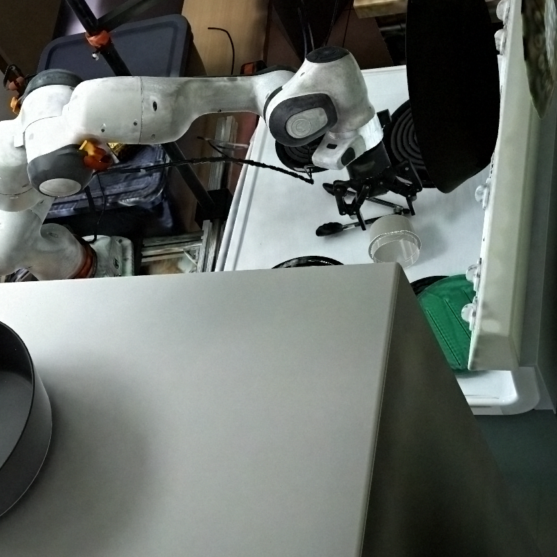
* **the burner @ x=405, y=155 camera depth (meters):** 2.33
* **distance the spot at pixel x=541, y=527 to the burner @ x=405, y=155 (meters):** 0.78
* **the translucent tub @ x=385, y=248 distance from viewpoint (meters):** 2.23
